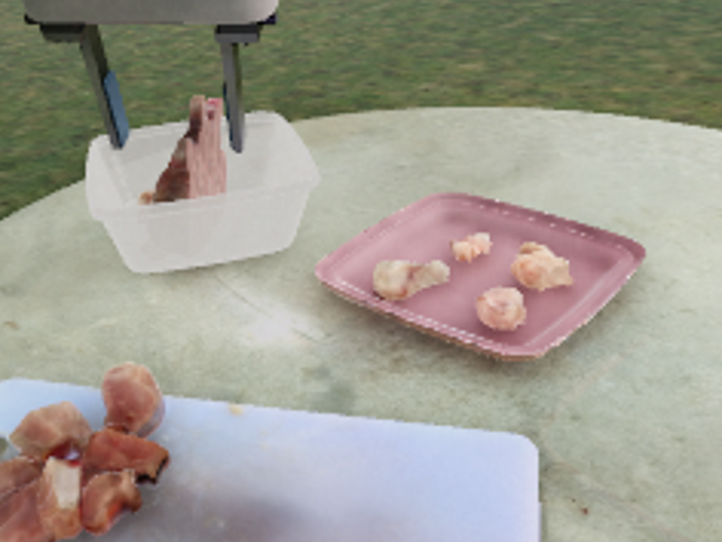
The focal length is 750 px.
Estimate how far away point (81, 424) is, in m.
0.400
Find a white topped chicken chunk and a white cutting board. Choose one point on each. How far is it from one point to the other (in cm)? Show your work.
White topped chicken chunk: at (53, 494), depth ≈ 34.2 cm
White cutting board: at (289, 519), depth ≈ 34.9 cm
Difference across the image ≈ 10.8 cm
Depth difference = 34.9 − 34.2 = 0.7 cm
Total distance = √(difference across the image² + depth difference²) = √(10.8² + 0.7²) = 10.8 cm
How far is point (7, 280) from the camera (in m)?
0.570
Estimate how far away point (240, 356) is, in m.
0.465
